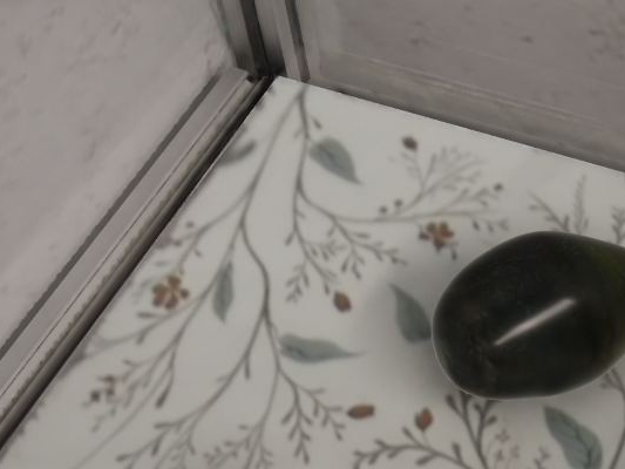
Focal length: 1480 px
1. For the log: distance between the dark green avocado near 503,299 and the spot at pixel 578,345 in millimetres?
30 millimeters
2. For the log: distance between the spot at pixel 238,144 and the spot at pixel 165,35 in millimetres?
66 millimeters
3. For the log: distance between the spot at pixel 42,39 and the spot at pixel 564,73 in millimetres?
235 millimeters
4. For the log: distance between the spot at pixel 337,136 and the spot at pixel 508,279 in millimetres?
158 millimeters
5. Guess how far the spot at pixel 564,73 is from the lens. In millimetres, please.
668 millimeters
